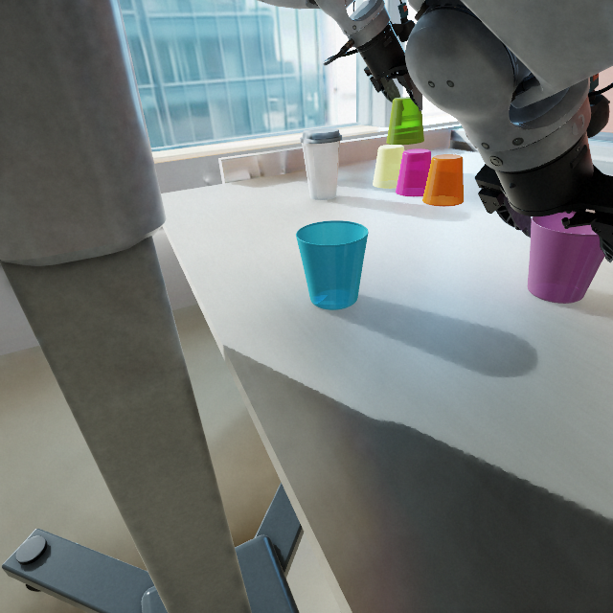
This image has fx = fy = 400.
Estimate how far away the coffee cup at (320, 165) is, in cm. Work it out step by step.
True size ≈ 13.8 cm
Edge pixels: (320, 128), (320, 200)
Size in pixels = 200 - 128 = 72 px
Depth = focal length * true size / size in pixels = 400 * 13.8 / 72 = 76.7 cm
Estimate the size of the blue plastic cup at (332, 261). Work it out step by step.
True size ≈ 10.4 cm
Edge pixels: (332, 220), (332, 310)
Size in pixels = 310 - 220 = 90 px
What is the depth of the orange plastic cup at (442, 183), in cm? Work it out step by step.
True size ≈ 9.7 cm
Edge pixels: (442, 154), (442, 206)
Size in pixels = 206 - 154 = 52 px
Depth = focal length * true size / size in pixels = 400 * 9.7 / 52 = 74.6 cm
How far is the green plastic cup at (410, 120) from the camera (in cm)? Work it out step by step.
True size ≈ 6.3 cm
Edge pixels: (390, 120), (422, 120)
Size in pixels = 422 - 390 = 32 px
Depth = focal length * true size / size in pixels = 400 * 6.3 / 32 = 78.8 cm
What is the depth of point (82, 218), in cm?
25.8
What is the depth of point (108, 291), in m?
0.30
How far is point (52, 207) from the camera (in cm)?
24.8
